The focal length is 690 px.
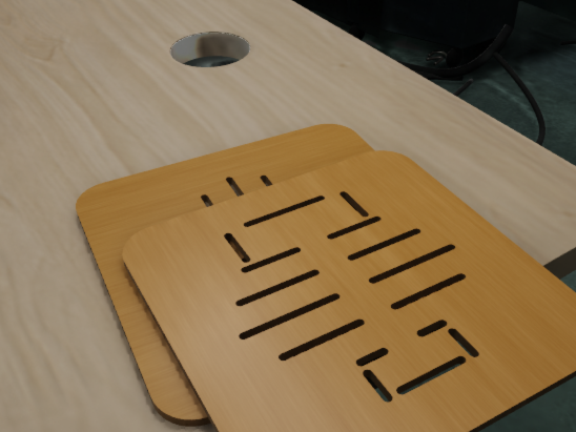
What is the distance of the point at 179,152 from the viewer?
0.343m

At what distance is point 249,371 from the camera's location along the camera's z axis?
0.746 ft

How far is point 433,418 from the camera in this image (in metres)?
0.212

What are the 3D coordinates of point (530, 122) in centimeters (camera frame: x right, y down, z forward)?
(58.3, -22.5, 164.9)

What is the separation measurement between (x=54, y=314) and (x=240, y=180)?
10.3 centimetres

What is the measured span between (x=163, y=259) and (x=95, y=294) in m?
0.030

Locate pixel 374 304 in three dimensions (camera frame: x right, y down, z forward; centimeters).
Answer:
(3.2, 3.2, 25.0)

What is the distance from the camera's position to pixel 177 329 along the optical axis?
24.2 cm

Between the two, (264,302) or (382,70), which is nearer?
(264,302)

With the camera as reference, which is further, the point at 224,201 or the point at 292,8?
the point at 292,8

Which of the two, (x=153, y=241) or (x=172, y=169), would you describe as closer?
(x=153, y=241)

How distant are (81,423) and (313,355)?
0.258ft

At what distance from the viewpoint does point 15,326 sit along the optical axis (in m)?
0.256

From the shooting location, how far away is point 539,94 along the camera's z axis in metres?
1.758

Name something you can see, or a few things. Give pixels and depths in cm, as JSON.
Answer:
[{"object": "orange brown wooden slotted board", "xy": [246, 313], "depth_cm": 24.7}]

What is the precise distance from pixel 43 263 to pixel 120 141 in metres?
0.092

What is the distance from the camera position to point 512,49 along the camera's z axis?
1.961 meters

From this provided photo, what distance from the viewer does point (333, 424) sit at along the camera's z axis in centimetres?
21.1
